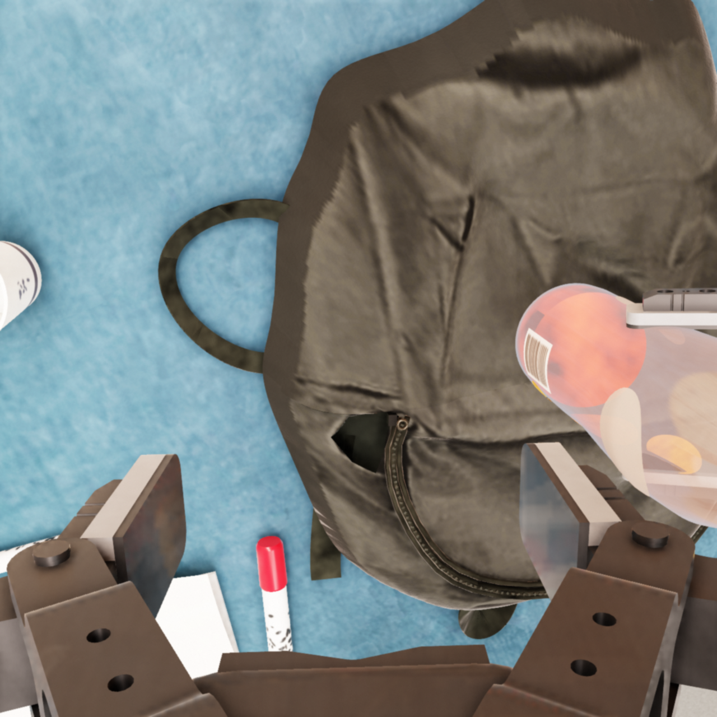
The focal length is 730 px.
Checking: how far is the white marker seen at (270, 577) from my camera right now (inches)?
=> 22.8in
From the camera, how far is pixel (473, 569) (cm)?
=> 55.2cm
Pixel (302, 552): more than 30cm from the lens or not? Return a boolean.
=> true
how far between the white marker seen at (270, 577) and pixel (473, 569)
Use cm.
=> 15.9cm
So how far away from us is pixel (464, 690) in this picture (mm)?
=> 78mm
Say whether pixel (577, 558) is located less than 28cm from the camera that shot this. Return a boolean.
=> true
